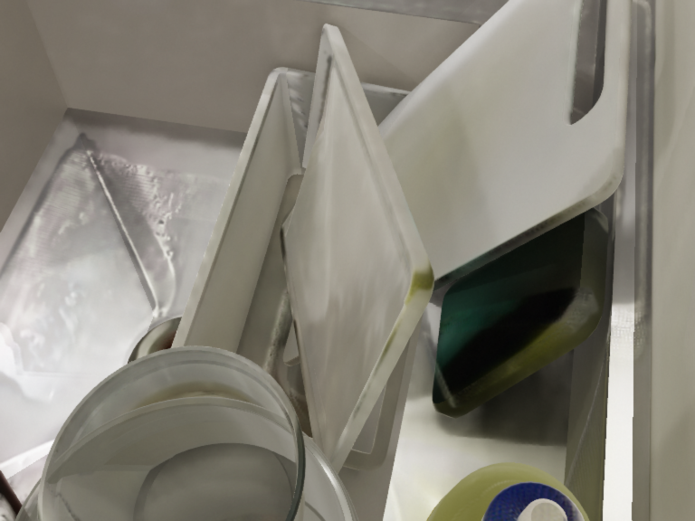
**Can you tell how far the clear tub located at (157, 434) is from the camera?**
The clear tub located at (157, 434) sits about 0.500 metres away.

**Can you tell how far the off-white rectangular tray located at (353, 341) is from the camera?**
The off-white rectangular tray located at (353, 341) sits about 0.501 metres away.

**Can you tell how far pixel (256, 366) is from the camera?**
Pixel (256, 366) sits about 0.461 metres away.

**Can you tell how far pixel (378, 307) is from the camera?**
Pixel (378, 307) sits about 0.473 metres away.

**Can you tell how far pixel (621, 374) is from the camera?**
Pixel (621, 374) sits about 0.365 metres away.

**Can you tell how far pixel (152, 126) is from the camera?**
Pixel (152, 126) sits about 0.818 metres away.

**As seen in the photo, which lies farther from the camera: pixel (5, 13) or pixel (437, 293)?**
The farther one is pixel (5, 13).

